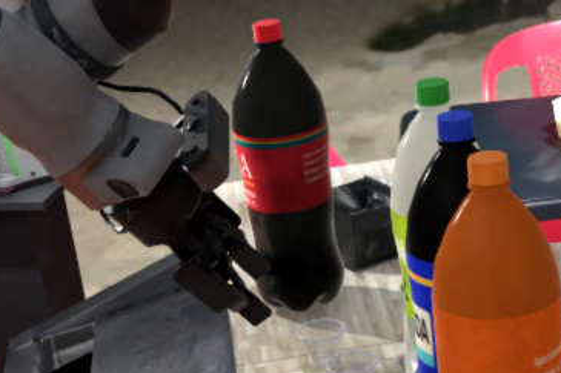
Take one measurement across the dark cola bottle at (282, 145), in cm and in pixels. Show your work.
Physical span ≈ 30.9 cm
Opposite edges: (269, 41), (303, 312)
Span in the image = √((303 − 269)² + (312 − 41)²) = 273 px
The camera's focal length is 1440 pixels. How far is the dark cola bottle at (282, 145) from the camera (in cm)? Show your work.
Distance = focal length × physical span ÷ span in the image = 1440 × 30.9 ÷ 273 = 163.0 cm
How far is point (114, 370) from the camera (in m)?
1.91
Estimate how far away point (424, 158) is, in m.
1.28
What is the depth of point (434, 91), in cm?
127.2
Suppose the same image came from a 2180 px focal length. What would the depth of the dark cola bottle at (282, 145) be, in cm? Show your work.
Distance = focal length × physical span ÷ span in the image = 2180 × 30.9 ÷ 273 = 246.7 cm
